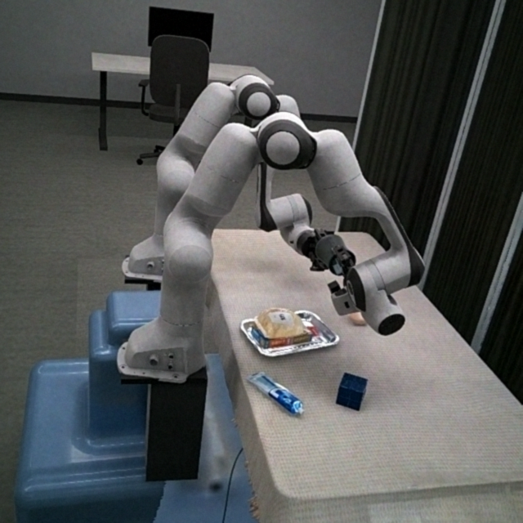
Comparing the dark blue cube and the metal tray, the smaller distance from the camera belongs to the dark blue cube.
